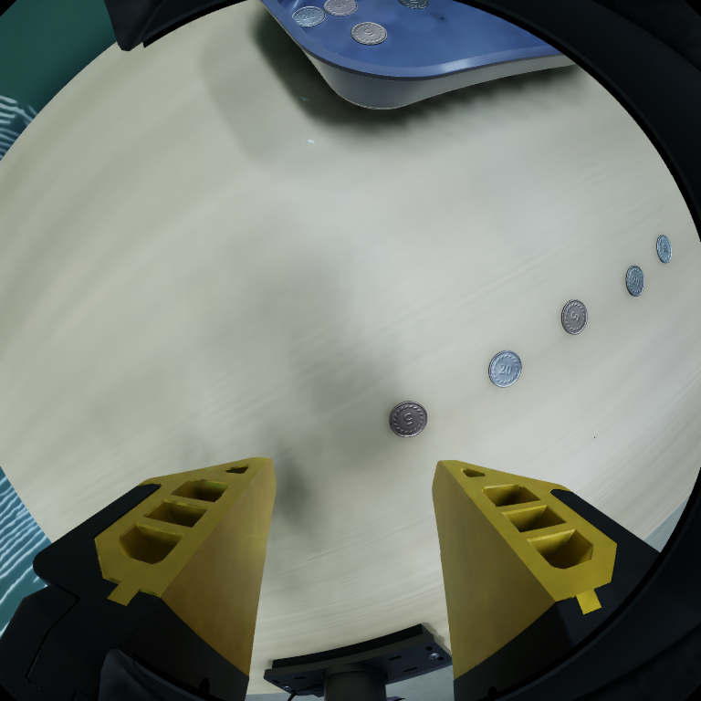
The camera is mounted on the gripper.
Q1. Looking at this photo, what's the depth of the coin seen at x=402, y=414? (Unit: cm)
A1. Roughly 20.0 centimetres

Q2. How far is the coin seen at x=402, y=414 from pixel x=336, y=351? (Unit: cm)
A2. Roughly 5.6 centimetres

Q3. Does pixel x=95, y=282 sit beyond the 30 centimetres mark from the camera?
A3. No

Q4. What depth does the camera see pixel x=336, y=27 at? (Unit: cm)
A4. Roughly 14.8 centimetres

Q5. I'd like to know the distance between pixel x=336, y=27 and pixel x=646, y=316. (Unit: cm)
A5. Roughly 31.5 centimetres

